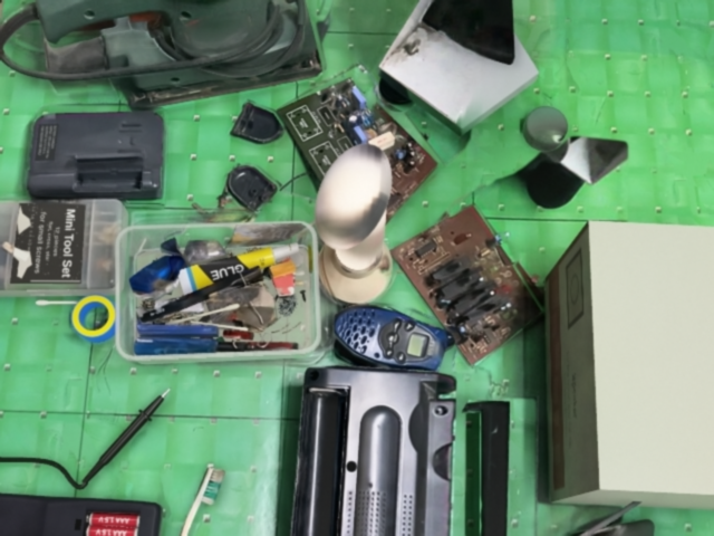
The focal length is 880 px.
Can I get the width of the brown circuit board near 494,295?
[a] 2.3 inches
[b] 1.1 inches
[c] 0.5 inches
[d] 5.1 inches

d

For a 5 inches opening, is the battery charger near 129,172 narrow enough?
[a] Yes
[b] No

a

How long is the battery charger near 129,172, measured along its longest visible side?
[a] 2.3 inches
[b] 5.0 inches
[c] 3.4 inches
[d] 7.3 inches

b

